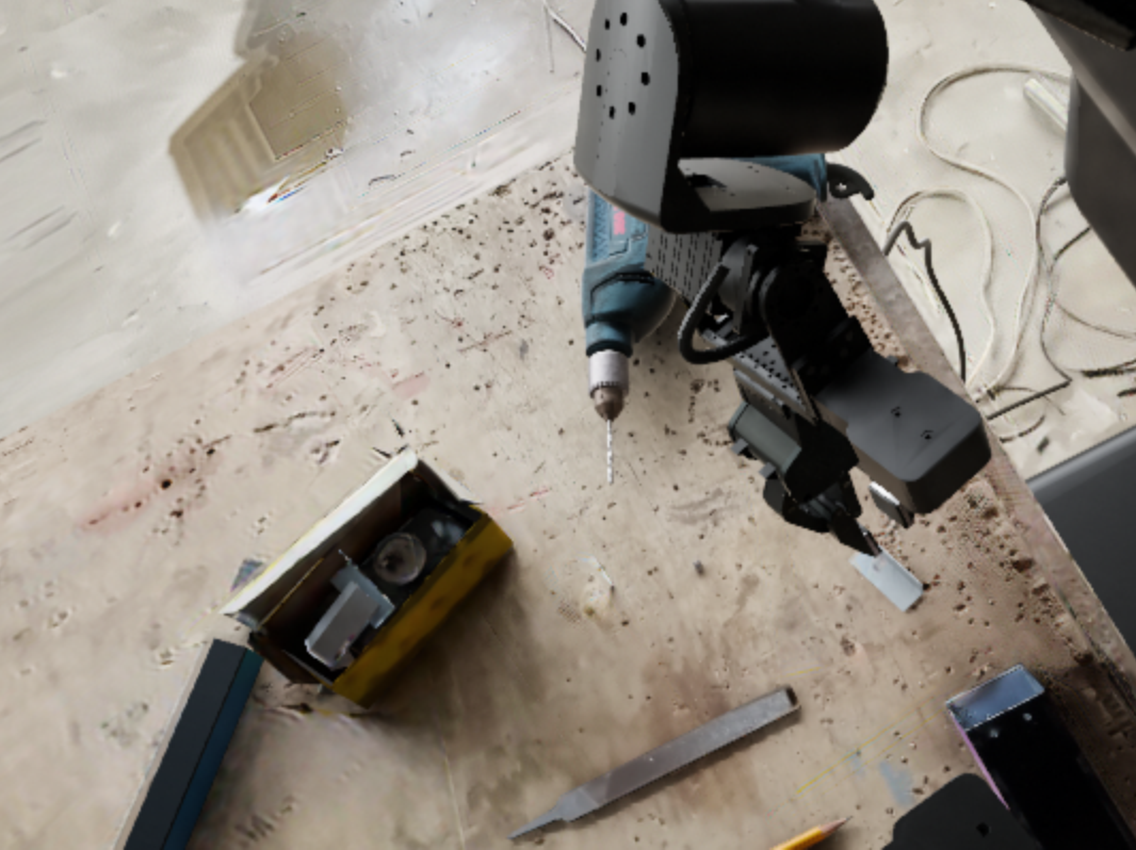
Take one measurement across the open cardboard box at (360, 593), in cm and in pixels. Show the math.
Physical size ≈ 15.6 cm
Edge pixels: (281, 673), (466, 488)
Size in the image = √((466 - 281)² + (673 - 488)²) = 262 px
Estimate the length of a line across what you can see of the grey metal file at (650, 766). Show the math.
Physical size ≈ 19.2 cm
Edge pixels: (507, 838), (794, 695)
Size in the image = √((794 - 507)² + (838 - 695)²) = 321 px
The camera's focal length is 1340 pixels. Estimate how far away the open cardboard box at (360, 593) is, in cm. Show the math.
Depth = focal length · physical size / size in the image = 1340 · 15.6 / 262 = 79.8 cm
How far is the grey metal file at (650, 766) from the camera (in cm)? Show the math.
Depth = focal length · physical size / size in the image = 1340 · 19.2 / 321 = 80.1 cm
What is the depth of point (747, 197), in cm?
60.1
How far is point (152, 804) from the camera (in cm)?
83.8
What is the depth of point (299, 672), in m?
0.81
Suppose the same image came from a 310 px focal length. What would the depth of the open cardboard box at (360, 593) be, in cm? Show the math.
Depth = focal length · physical size / size in the image = 310 · 15.6 / 262 = 18.5 cm
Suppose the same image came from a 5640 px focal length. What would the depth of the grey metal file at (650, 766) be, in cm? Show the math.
Depth = focal length · physical size / size in the image = 5640 · 19.2 / 321 = 337.3 cm
